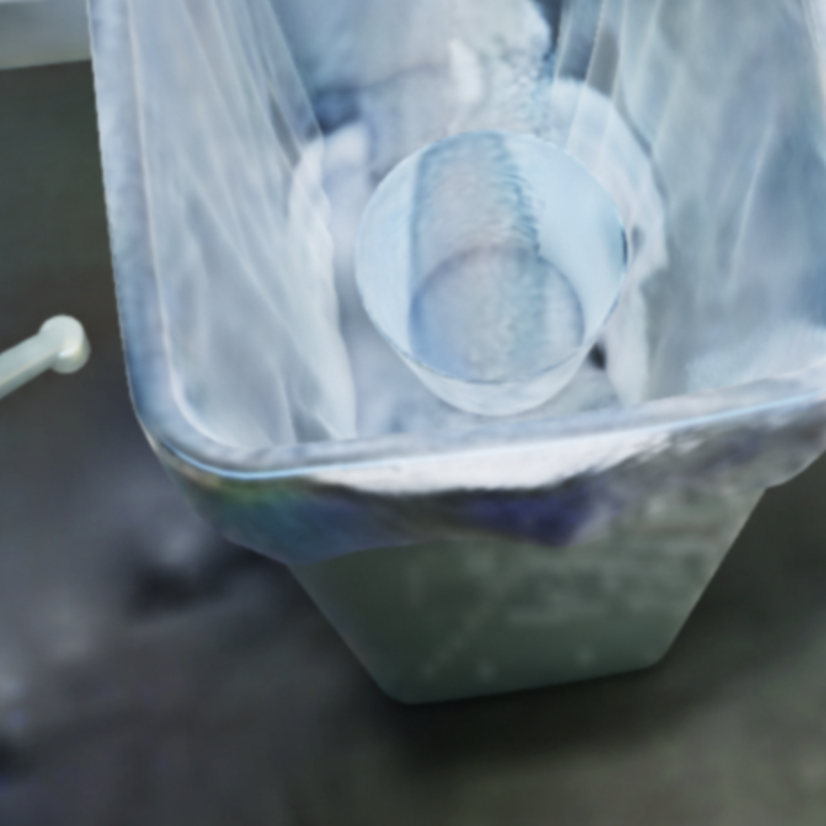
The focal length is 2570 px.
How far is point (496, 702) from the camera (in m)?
1.650
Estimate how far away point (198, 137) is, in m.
1.094
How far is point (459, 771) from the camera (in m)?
1.633
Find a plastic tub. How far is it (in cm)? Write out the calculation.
Location: (462, 285)
Opposite edges: (414, 372), (563, 149)
Span in pixels = √((563 − 414)² + (372 − 149)²) = 268 px
Real span ≈ 15.4 cm
Distance from the camera = focal length × real span / span in pixels = 2570 × 15.4 / 268 = 147.7 cm
